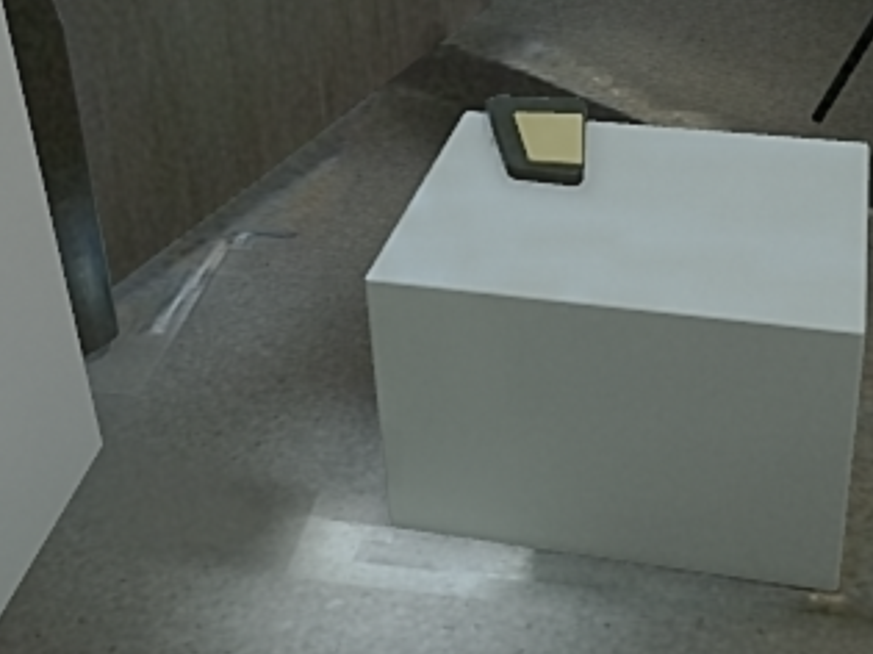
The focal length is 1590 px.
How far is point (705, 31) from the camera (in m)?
2.606
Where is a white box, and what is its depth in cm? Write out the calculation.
Position in the image: (672, 322)
Opposite edges: (366, 296), (861, 367)
Apparent span = √((861 − 366)² + (367 − 296)²) = 500 px
Real span ≈ 45.7 cm
Distance from the camera = focal length × real span ÷ apparent span = 1590 × 45.7 ÷ 500 = 145.3 cm
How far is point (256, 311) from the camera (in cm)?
199.8
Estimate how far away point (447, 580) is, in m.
1.590
